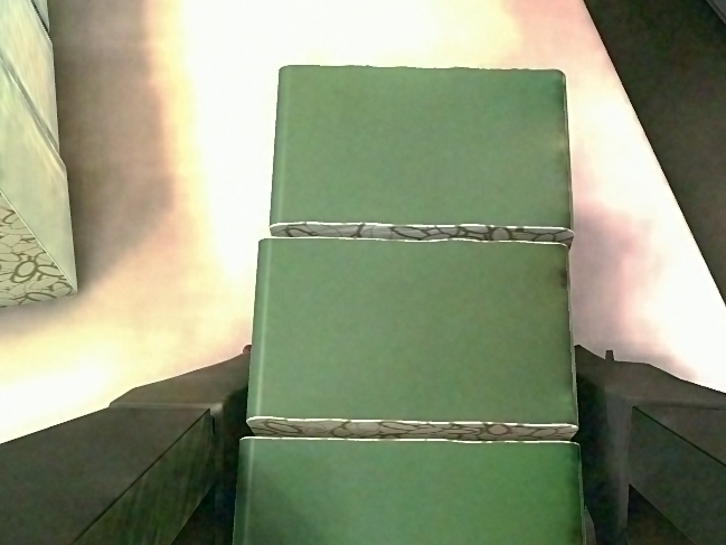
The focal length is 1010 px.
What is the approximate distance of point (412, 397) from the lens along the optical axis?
10.6 centimetres

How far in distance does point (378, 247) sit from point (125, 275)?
54 millimetres

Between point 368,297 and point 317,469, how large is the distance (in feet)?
0.06

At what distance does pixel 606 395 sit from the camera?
11.3 centimetres

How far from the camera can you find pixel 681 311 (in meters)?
0.15

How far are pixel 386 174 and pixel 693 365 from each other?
0.06 m

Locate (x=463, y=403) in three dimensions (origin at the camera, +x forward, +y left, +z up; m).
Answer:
(0.106, -0.011, -0.014)

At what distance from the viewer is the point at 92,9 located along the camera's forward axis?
168 mm

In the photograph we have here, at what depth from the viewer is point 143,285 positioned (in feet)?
0.49

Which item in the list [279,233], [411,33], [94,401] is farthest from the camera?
[411,33]

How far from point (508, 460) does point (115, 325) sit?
0.07 meters

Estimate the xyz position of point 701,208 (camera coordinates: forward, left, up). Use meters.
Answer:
(0.162, -0.055, 0.010)

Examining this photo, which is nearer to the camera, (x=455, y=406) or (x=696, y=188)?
(x=455, y=406)

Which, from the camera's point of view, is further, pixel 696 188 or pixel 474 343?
pixel 696 188

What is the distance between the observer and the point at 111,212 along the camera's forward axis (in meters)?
0.15

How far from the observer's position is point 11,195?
0.400ft

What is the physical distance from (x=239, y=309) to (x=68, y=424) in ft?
0.17

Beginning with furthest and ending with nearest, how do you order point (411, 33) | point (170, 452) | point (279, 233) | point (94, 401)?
point (411, 33) > point (94, 401) > point (279, 233) > point (170, 452)

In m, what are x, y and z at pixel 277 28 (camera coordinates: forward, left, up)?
(0.167, 0.014, 0.040)

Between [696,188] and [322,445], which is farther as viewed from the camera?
[696,188]

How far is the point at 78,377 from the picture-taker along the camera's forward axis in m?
0.14

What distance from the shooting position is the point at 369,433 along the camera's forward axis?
110 millimetres

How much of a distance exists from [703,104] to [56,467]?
0.13 meters
